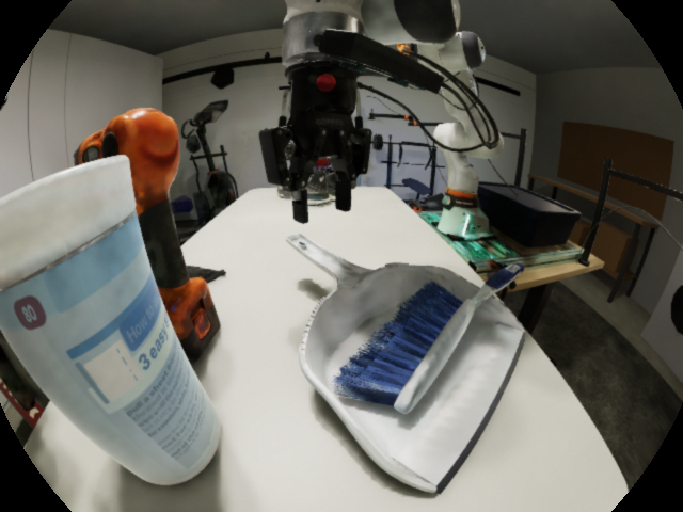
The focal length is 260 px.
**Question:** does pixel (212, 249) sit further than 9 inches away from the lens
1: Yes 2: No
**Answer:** 1

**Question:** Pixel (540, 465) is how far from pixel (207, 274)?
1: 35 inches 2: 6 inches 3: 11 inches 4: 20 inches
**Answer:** 4

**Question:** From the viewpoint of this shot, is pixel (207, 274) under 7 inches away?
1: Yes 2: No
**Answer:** 2

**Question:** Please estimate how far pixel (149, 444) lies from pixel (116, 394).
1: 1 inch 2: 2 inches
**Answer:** 2

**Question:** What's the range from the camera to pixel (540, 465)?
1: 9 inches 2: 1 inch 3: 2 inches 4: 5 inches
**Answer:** 4

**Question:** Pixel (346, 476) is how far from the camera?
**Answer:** 6 inches

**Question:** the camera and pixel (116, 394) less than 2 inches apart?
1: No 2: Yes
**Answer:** 1

